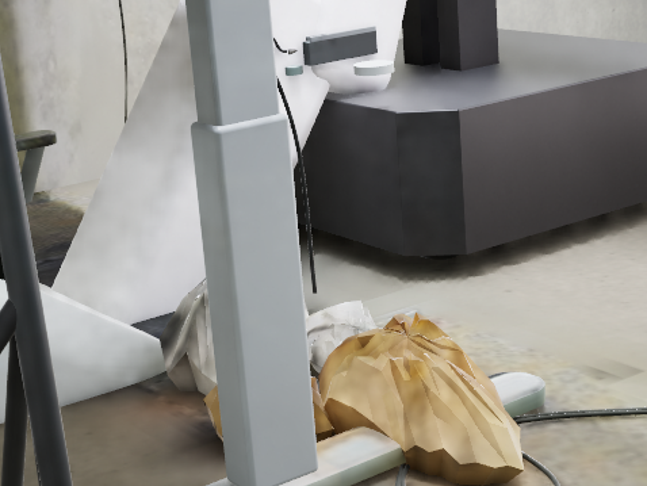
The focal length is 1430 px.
the point at [81, 245] to the crumpled brown paper near [462, 442] straight line ... 84 centimetres
front-most of the crumpled brown paper near [462, 442], the point at [490, 153] ... the crumpled brown paper near [462, 442]
estimated depth of the point at [288, 182] ... 132 centimetres
the point at [81, 245] rearward offset from the point at [10, 455] ... 106 centimetres
the point at [210, 270] depth estimate ... 133 centimetres
the point at [242, 233] depth value ... 130 centimetres
lens-to-point at [23, 71] distance ... 270 centimetres
range the point at [210, 270] to the point at [490, 153] ... 78 centimetres
